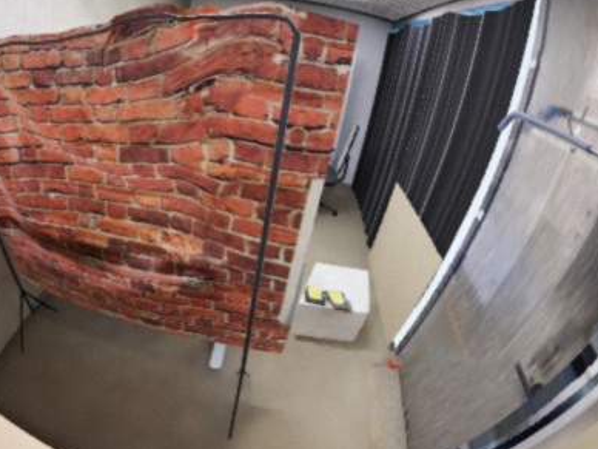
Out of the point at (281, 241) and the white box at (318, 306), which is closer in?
the point at (281, 241)
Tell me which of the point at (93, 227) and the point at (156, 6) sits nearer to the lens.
the point at (156, 6)
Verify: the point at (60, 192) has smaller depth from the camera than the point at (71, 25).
yes
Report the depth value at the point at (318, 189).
0.889 m
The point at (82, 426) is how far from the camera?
1.009 m
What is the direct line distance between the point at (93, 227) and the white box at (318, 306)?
1.328 m
